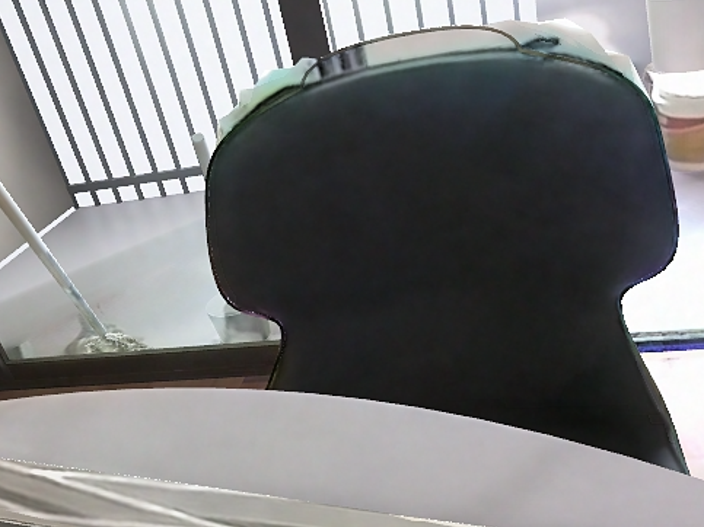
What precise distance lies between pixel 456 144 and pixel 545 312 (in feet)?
0.670

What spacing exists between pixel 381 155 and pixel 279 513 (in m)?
0.521

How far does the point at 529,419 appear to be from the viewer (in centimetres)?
78.2

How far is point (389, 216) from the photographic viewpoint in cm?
79.5

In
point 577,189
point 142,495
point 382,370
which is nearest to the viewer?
point 142,495

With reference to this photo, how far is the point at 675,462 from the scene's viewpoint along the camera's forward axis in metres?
0.679

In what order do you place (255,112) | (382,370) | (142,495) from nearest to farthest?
(142,495) < (255,112) < (382,370)

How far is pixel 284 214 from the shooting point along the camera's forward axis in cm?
81.6

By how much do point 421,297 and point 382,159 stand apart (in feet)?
0.524

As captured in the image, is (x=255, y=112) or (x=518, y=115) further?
(x=255, y=112)

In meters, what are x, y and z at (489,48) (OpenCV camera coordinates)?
(0.136, -0.212, 0.724)

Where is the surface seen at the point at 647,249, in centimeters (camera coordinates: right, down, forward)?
(29.5, -1.4, 72.0)

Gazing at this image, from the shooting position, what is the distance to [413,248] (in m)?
0.797

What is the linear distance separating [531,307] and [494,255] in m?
0.071

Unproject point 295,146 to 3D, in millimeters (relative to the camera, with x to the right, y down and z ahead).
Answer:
(-62, -128, 796)

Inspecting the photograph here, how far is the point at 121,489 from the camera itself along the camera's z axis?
1.155ft

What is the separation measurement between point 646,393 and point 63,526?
595mm

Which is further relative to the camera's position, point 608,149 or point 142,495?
point 608,149

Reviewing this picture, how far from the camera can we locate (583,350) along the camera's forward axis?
2.536 feet

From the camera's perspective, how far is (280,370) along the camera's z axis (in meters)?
0.852

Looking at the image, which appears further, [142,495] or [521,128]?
[521,128]

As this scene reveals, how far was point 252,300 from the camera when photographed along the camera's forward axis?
2.753 feet

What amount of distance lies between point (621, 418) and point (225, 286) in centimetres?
45.5
